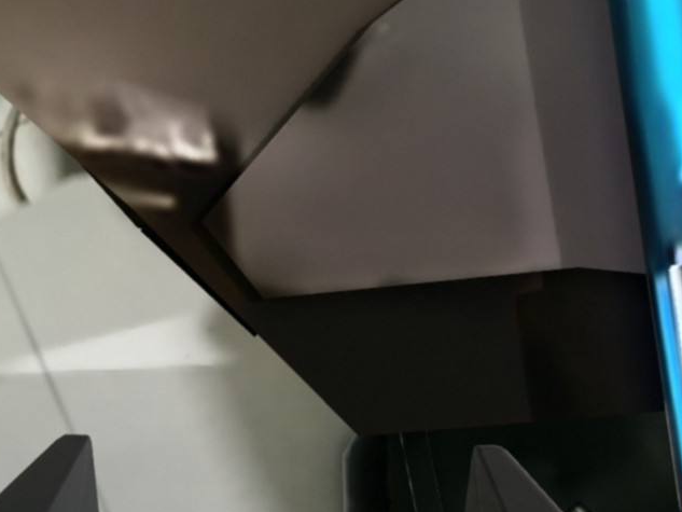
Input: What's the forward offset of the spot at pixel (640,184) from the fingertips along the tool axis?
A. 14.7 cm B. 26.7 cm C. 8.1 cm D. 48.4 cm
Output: C. 8.1 cm
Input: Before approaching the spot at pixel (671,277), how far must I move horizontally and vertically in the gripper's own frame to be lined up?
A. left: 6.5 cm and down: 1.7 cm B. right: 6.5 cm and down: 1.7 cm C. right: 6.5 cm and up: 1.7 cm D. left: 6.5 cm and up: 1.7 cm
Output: B. right: 6.5 cm and down: 1.7 cm
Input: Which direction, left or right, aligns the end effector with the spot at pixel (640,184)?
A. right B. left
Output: A. right
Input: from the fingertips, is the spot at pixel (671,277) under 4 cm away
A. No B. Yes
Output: A. No
